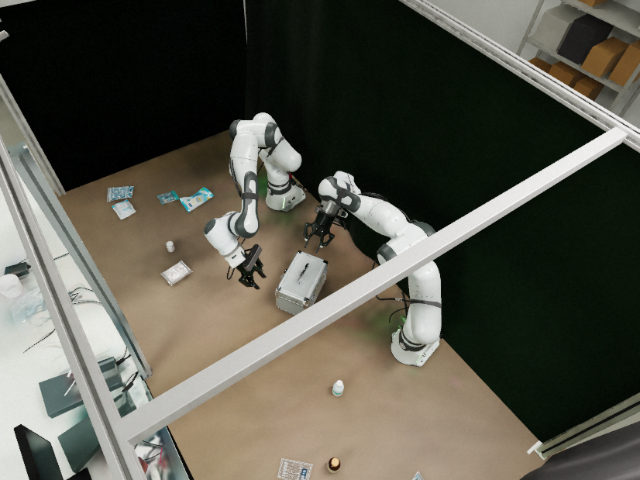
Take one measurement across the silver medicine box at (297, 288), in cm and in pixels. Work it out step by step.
Actual size ≈ 28.4 cm
Opposite edges: (286, 311), (314, 255)
Apparent size = √((314 - 286)² + (311 - 255)²) = 63 px
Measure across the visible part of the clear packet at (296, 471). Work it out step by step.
Actual size ≈ 11.5 cm
Opposite edges: (279, 467), (309, 475)
Apparent size = √((309 - 279)² + (475 - 467)²) = 31 px
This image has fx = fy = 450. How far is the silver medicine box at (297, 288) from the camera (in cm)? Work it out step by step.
Depth = focal length · actual size / apparent size = 450 · 28.4 / 63 = 202.9 cm
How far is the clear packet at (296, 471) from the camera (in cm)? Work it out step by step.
Depth = focal length · actual size / apparent size = 450 · 11.5 / 31 = 166.9 cm
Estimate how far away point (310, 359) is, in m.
1.926
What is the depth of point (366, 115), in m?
1.849
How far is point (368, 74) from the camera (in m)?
1.733
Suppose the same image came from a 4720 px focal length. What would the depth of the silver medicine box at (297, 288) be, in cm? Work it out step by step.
Depth = focal length · actual size / apparent size = 4720 · 28.4 / 63 = 2127.7 cm
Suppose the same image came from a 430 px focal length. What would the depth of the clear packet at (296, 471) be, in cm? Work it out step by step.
Depth = focal length · actual size / apparent size = 430 · 11.5 / 31 = 159.5 cm
